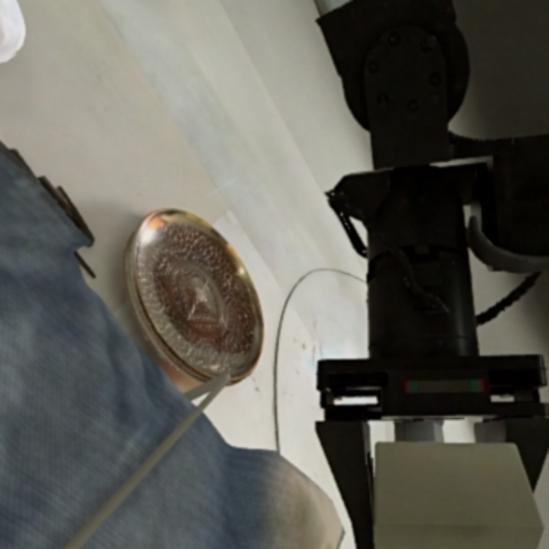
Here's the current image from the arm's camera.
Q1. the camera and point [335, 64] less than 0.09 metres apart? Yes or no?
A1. no

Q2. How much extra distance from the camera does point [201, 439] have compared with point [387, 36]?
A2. 0.133 metres

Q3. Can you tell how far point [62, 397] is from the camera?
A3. 0.233 metres

